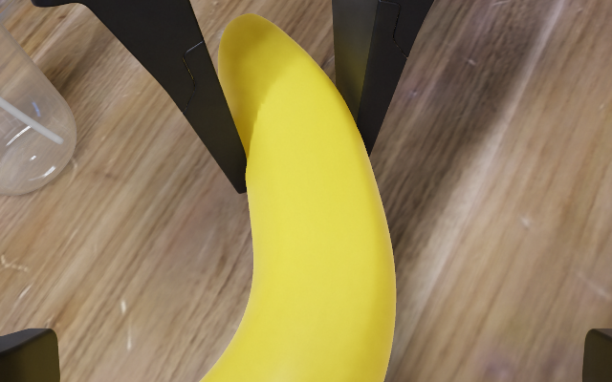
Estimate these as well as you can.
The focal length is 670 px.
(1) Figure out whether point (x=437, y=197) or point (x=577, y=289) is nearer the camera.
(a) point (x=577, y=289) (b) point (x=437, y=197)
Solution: a
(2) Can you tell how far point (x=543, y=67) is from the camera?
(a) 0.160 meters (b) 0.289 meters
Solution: b
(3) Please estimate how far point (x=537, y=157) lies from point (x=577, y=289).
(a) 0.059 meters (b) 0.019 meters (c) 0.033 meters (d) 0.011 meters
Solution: a
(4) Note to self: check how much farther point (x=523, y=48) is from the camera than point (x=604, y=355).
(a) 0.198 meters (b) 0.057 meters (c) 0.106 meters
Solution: a
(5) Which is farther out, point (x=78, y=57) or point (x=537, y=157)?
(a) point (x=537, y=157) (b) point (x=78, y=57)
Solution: b
